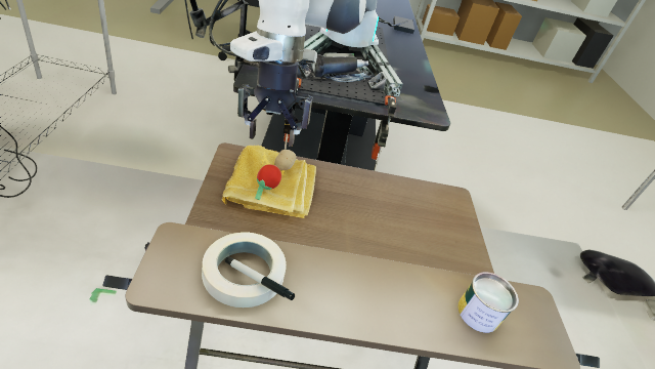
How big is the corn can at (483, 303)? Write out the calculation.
Real span ≈ 8.5 cm
Opposite edges: (466, 323), (506, 279)
Span in the image = √((506 − 466)² + (323 − 279)²) = 59 px
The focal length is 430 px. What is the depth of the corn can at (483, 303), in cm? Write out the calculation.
Distance from the camera = focal length × real span / span in the image = 430 × 8.5 / 59 = 61.9 cm
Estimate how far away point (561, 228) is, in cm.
219.3
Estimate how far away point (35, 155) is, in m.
1.881
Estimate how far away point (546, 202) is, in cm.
233.7
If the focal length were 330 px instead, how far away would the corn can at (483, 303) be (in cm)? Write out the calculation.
Distance from the camera = focal length × real span / span in the image = 330 × 8.5 / 59 = 47.5 cm
